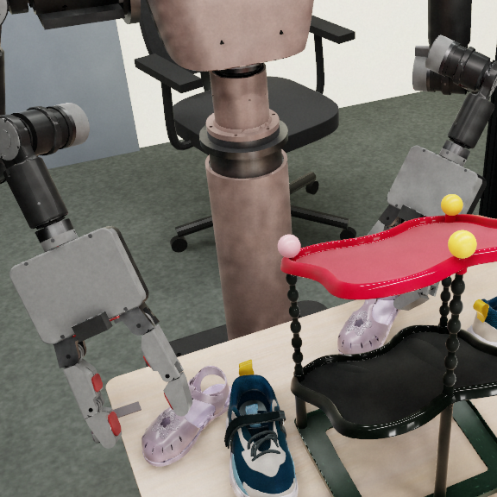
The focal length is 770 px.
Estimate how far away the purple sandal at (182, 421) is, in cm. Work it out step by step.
Real span ≈ 17.5 cm
Edges: (146, 461), (225, 376)
Span in pixels = √((225 − 146)² + (461 − 376)²) = 116 px
Distance from the camera = focal length × real span ÷ span in pixels = 770 × 17.5 ÷ 116 = 116.2 cm
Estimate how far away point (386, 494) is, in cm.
109.6
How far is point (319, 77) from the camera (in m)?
2.660
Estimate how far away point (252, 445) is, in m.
1.087
